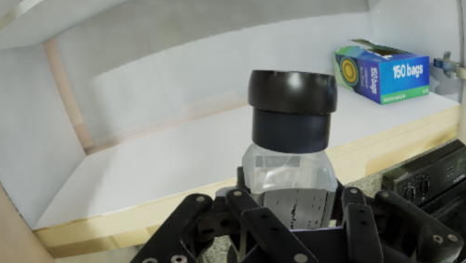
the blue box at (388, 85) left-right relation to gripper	right
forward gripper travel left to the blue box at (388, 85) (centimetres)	22.6
